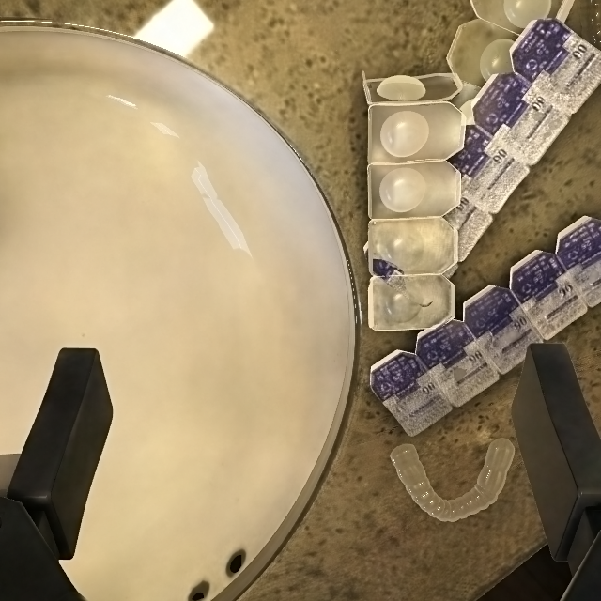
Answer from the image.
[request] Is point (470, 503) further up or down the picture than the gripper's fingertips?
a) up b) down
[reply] b) down
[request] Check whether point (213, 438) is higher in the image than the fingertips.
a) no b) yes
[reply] a) no
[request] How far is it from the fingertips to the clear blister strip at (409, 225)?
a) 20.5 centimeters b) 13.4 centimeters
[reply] a) 20.5 centimeters
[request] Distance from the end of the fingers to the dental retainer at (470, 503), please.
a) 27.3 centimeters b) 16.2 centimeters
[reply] a) 27.3 centimeters
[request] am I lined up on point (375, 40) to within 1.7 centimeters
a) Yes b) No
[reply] b) No
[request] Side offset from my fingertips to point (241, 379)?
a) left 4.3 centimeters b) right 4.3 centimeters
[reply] a) left 4.3 centimeters
